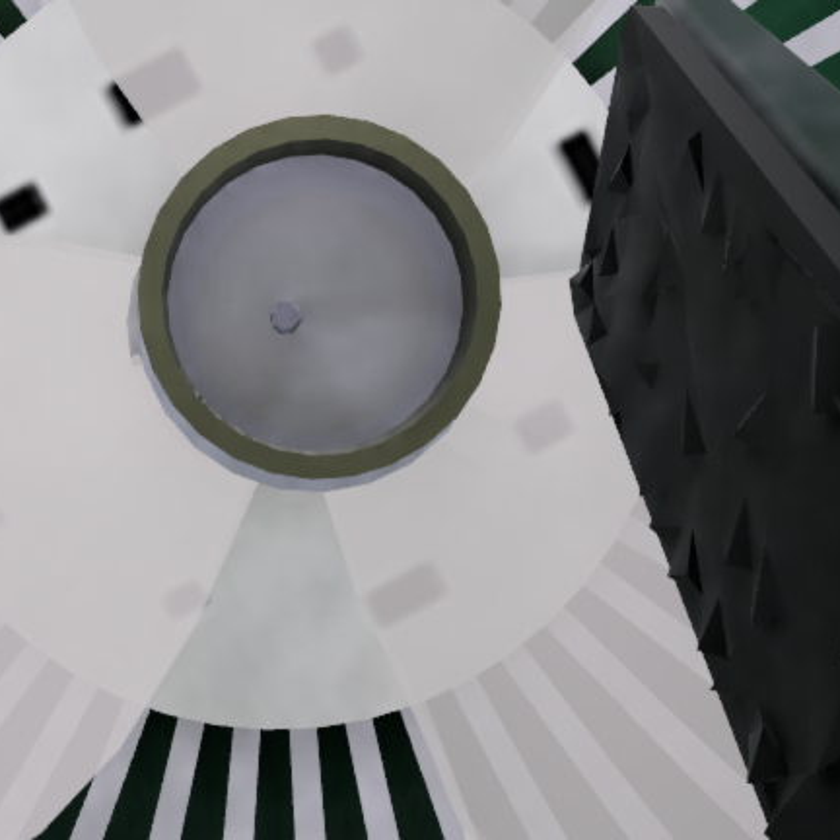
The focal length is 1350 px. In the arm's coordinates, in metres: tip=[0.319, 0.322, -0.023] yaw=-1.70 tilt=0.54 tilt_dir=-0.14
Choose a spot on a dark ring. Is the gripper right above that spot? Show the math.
Dark ring: pixel (343, 135)
Spot straight below the gripper: (273, 203)
Gap right in the picture ≈ 0.005 m
Gap up in the picture ≈ 0.005 m
Picture right, in the arm's axes = (cos(yaw), sin(yaw)) = (cos(-1.70), sin(-1.70)) = (-0.129, -0.992)
Picture up, in the arm's axes = (-sin(yaw), cos(yaw)) = (0.992, -0.129)
Move = gap right × picture right + gap up × picture up = 0.005 × (-0.129, -0.992) + 0.005 × (0.992, -0.129) = (0.004, -0.006) m
Target = tip + move = (0.319, 0.322) + (0.004, -0.006) = (0.323, 0.316) m
Distance to move = √(0.004² + (-0.006)²) = 0.007 m
Lined up (within 0.02 m)? 0.007 < 0.02, so yes
